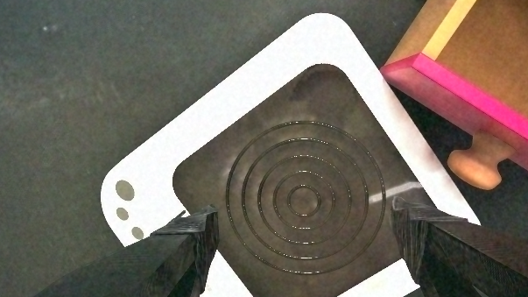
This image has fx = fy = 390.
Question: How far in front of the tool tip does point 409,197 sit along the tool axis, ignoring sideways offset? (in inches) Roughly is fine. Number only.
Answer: 2

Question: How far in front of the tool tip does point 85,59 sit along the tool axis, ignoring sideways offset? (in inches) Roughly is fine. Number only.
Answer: 5

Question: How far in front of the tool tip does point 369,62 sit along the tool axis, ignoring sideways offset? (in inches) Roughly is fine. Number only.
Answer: 3

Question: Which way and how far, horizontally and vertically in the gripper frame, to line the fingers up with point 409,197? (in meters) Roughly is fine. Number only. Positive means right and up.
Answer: (+0.06, -0.03)

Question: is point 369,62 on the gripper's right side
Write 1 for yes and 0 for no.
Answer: 1

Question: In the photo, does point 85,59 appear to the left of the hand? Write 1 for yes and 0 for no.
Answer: 1

